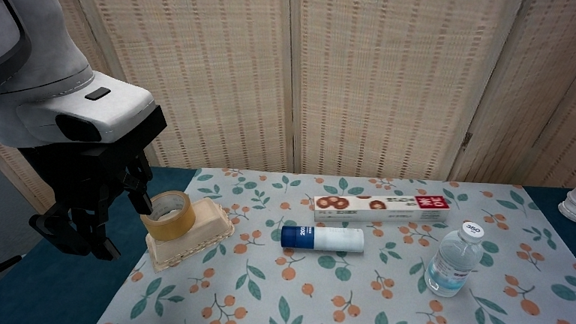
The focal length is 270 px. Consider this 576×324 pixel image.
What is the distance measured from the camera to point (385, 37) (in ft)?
2.085

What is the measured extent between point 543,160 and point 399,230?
0.714 m

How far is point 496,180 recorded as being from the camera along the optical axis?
98.3 centimetres

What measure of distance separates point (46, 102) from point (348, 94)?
682 mm

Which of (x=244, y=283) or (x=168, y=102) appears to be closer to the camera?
(x=244, y=283)

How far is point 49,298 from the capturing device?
51.5cm

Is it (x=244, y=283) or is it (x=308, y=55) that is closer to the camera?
(x=244, y=283)

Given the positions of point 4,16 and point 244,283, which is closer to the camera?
point 4,16

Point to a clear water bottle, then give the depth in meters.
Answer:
[444,280], 0.460 meters

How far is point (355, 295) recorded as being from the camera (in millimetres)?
499

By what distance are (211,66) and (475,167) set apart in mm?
837

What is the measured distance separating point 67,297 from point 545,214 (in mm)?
1061

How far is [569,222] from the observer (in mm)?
614

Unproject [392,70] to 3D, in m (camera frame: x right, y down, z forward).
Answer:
(0.262, -0.230, 0.666)

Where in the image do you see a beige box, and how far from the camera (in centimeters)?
[165, 256], 55.6 centimeters

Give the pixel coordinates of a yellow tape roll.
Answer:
(162, 202)

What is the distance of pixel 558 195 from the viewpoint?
2.236 feet

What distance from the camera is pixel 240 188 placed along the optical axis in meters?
0.741

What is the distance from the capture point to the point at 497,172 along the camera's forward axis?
3.082 feet

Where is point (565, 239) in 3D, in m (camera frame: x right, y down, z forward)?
(0.604, 0.169, 0.579)
